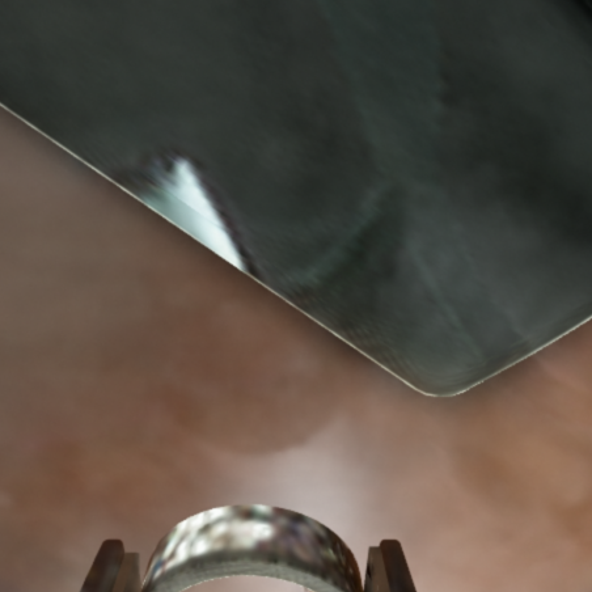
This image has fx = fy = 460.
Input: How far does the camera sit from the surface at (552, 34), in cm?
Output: 6.5 centimeters
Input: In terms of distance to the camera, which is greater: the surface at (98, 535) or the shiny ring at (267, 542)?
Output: the surface at (98, 535)
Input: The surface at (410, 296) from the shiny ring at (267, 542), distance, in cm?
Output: 5.2 centimeters
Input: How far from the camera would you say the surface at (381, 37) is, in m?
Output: 0.066 meters
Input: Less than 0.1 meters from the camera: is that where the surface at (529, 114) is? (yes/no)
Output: yes
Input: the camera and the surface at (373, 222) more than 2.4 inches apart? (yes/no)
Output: yes
